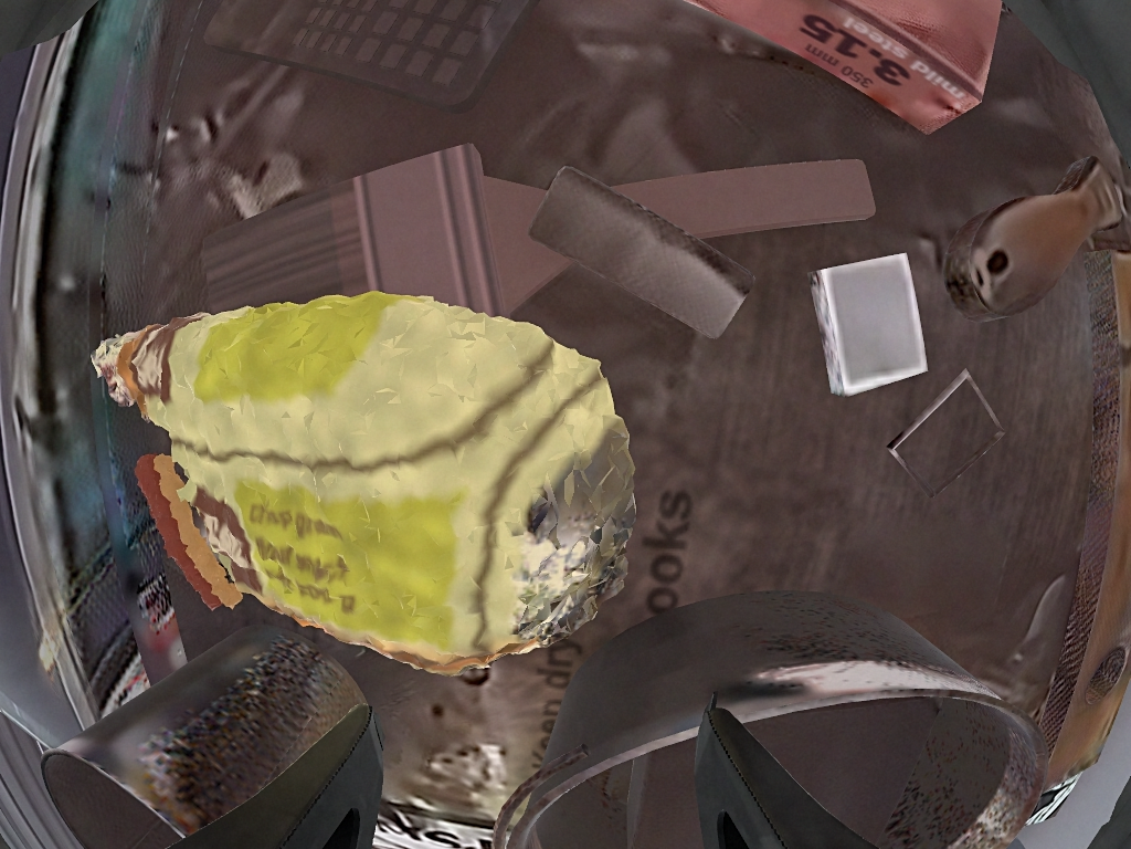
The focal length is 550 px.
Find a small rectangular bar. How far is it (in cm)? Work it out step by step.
Pixel: (716, 291)
Endpoints: (623, 288), (662, 216)
Span in the image = √((662 - 623)² + (288 - 216)²) = 82 px
True span ≈ 2.6 cm
Distance = focal length · true span / span in the image = 550 · 2.6 / 82 = 17.4 cm
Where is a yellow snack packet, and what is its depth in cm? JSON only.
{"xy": [361, 501], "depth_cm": 14.0}
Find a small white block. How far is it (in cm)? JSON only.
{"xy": [876, 335], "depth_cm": 16.4}
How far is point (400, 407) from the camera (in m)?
0.135
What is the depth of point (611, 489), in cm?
15.6
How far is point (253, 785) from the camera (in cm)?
12.8
